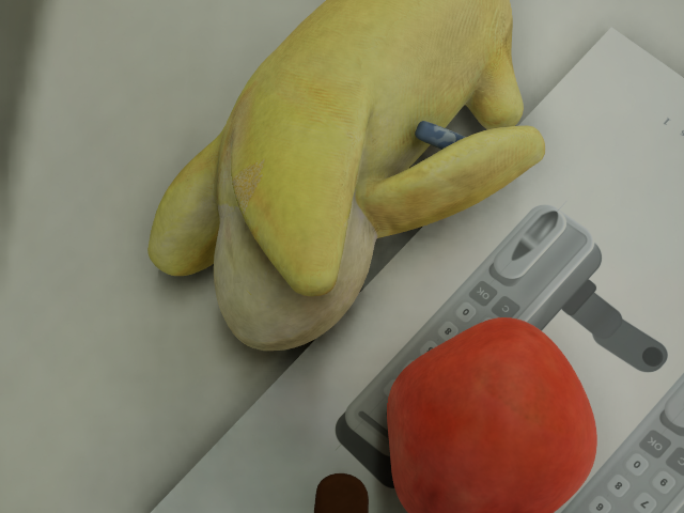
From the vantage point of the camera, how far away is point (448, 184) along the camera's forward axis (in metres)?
0.207

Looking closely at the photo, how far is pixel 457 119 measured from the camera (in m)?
0.258

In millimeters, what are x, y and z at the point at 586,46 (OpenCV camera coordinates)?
(79, -68, 259)

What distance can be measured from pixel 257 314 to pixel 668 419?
117mm

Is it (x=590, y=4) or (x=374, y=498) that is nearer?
(x=374, y=498)

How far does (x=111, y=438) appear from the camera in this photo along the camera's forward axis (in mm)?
243

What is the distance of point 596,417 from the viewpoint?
8.87 inches

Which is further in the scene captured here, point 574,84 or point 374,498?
point 574,84

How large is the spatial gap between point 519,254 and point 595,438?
0.206ft

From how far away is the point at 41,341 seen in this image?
0.254m

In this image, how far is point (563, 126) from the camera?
0.247 m

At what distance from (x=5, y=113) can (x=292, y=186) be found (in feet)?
0.461

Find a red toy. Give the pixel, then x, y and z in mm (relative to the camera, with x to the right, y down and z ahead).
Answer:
(502,424), at (35, 37, 175)

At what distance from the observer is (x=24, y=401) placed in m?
0.250

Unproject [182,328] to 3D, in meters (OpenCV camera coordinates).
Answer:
(-0.050, 0.022, 0.250)

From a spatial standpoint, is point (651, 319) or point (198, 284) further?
point (198, 284)

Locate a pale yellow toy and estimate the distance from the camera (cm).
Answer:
[348, 108], 20.0 cm

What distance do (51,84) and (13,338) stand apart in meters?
0.089

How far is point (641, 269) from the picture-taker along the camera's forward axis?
23.5 centimetres
